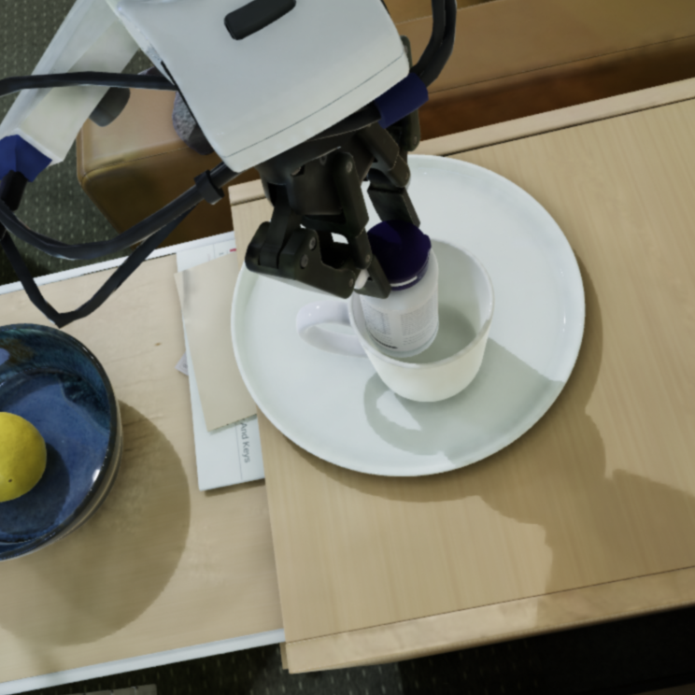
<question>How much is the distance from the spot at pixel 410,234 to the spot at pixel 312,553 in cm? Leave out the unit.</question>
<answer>24.2</answer>
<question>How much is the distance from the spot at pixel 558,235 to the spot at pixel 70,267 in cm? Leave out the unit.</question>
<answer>121.3</answer>
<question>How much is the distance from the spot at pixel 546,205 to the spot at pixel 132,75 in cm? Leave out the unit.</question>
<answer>40.0</answer>
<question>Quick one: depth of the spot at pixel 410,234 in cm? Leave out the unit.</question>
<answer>42.0</answer>
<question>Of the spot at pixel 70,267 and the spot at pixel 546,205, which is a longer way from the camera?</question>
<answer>spot at pixel 70,267</answer>
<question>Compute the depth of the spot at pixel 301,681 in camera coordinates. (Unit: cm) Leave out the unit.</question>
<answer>117.7</answer>
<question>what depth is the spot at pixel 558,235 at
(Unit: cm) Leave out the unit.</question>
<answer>57.1</answer>
